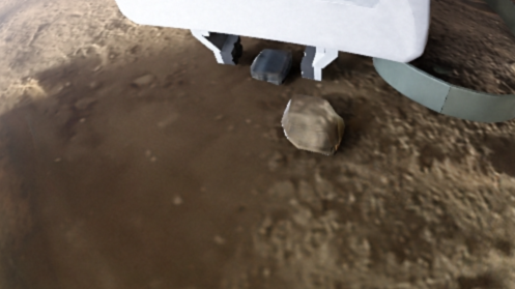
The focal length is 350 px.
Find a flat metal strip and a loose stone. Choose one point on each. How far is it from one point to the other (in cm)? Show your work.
Flat metal strip: at (435, 95), depth ≈ 21.3 cm
Loose stone: at (318, 120), depth ≈ 20.0 cm
Difference across the image ≈ 8.4 cm
Depth difference = 21.3 − 20.0 = 1.3 cm
Distance = √(difference across the image² + depth difference²) = √(8.4² + 1.3²) = 8.5 cm
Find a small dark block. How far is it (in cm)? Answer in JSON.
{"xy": [268, 64], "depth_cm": 25.4}
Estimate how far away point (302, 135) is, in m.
0.200
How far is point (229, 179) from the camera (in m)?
0.194
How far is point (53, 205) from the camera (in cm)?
18.5
